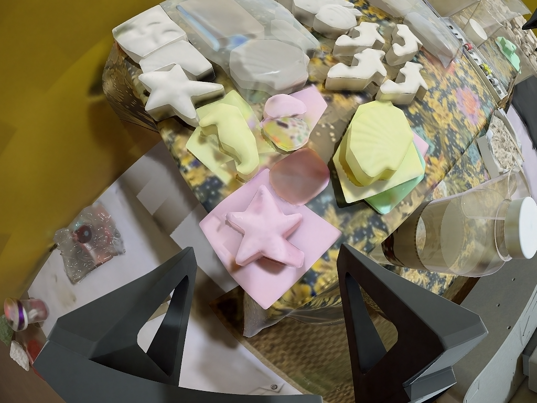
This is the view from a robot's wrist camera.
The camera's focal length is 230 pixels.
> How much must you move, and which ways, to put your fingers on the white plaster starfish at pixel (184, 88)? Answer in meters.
0.069 m left / 0.077 m up / 0.108 m forward.
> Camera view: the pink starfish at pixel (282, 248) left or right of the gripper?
Right.
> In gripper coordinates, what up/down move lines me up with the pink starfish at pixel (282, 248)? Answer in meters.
0.026 m down.
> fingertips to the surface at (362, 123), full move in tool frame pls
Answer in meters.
0.070 m right / 0.053 m up / 0.077 m forward.
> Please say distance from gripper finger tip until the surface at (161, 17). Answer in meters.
0.269 m.
